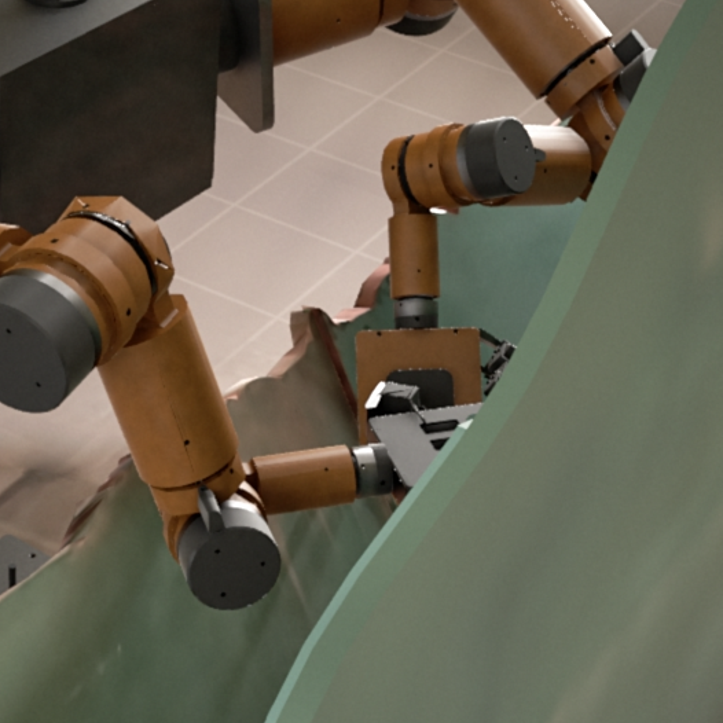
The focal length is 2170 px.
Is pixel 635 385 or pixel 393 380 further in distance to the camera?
pixel 393 380

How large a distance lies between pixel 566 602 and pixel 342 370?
1.866ft

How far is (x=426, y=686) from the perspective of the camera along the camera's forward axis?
160.4 centimetres

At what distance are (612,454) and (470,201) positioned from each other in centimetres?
46.3

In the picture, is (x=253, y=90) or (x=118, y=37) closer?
(x=118, y=37)

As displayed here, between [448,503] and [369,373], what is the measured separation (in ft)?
2.29

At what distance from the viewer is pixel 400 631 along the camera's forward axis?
1.51m

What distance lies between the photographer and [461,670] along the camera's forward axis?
1663mm

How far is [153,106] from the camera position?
2.21m

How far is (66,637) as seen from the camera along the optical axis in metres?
2.00

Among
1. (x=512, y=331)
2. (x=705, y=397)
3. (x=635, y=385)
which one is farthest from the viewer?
(x=512, y=331)

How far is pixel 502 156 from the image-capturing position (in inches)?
84.08

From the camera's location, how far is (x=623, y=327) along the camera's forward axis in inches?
67.45

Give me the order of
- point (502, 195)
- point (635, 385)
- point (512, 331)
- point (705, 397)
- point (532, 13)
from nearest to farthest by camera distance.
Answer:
1. point (635, 385)
2. point (705, 397)
3. point (502, 195)
4. point (532, 13)
5. point (512, 331)

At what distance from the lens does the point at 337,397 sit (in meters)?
2.35

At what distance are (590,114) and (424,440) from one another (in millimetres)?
598

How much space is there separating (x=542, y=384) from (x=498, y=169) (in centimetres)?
57.9

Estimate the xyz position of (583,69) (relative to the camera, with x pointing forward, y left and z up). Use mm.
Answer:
(2336, -238, 314)

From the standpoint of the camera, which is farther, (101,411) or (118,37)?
(101,411)

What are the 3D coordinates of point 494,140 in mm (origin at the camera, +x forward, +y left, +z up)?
(2128, -130, 216)

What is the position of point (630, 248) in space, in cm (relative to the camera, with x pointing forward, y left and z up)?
(165.4, -20.4, 8.6)

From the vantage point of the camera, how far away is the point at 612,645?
205.0cm

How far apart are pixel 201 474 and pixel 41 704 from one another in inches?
14.76
